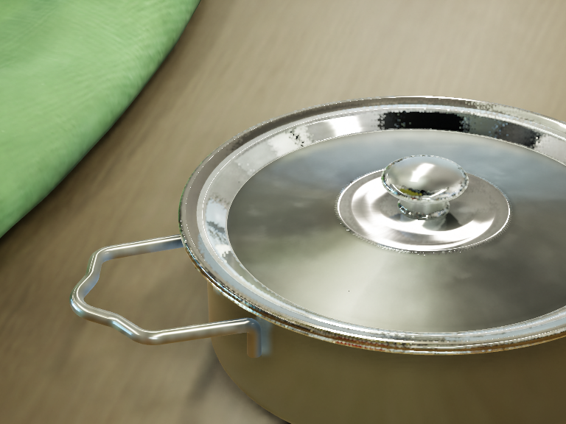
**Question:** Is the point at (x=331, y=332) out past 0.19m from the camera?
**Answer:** yes

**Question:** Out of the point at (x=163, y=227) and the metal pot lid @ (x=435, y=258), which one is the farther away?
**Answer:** the point at (x=163, y=227)

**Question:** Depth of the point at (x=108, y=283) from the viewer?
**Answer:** 0.459m

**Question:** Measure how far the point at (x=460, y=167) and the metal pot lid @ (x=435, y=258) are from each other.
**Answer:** 0.024m

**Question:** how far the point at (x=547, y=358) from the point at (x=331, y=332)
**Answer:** 0.043m

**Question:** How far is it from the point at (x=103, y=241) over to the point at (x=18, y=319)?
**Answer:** 0.036m

